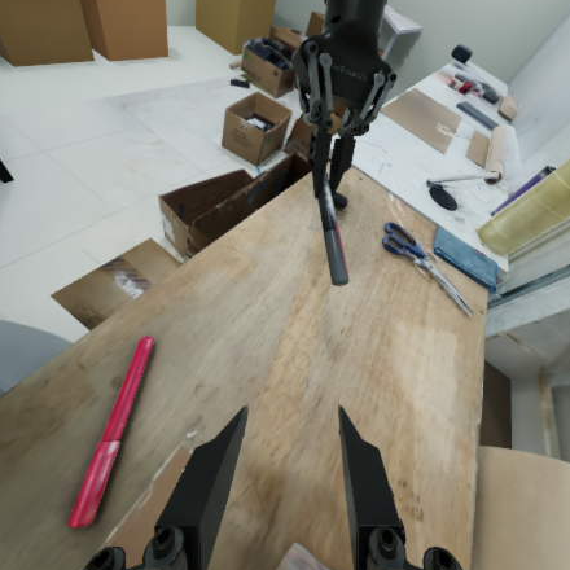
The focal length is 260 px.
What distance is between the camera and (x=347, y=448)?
109 mm

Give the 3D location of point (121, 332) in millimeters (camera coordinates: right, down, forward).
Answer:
(-170, 41, 307)

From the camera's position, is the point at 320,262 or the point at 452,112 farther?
the point at 452,112

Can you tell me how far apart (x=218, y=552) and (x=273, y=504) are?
0.051 m

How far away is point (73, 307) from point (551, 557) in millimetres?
830

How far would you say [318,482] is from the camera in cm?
29.7

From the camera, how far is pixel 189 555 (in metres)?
0.092

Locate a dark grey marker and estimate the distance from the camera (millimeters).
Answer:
(328, 209), 226 millimeters

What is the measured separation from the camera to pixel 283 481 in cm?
29.0

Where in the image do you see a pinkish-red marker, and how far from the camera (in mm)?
(127, 391), 275 mm

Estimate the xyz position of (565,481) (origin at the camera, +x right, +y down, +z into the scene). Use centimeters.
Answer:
(30.0, 20.0, 28.2)

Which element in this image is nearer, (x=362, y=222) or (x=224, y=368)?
(x=224, y=368)

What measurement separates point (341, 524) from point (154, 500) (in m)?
0.172

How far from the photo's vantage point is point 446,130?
88.0 centimetres

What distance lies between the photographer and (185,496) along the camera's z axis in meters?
0.097

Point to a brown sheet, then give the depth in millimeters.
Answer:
[428,114], 907 millimeters

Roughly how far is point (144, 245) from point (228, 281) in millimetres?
494

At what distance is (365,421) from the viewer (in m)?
0.333

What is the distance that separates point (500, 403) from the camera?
0.523m

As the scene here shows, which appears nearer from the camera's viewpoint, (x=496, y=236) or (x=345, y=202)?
(x=345, y=202)
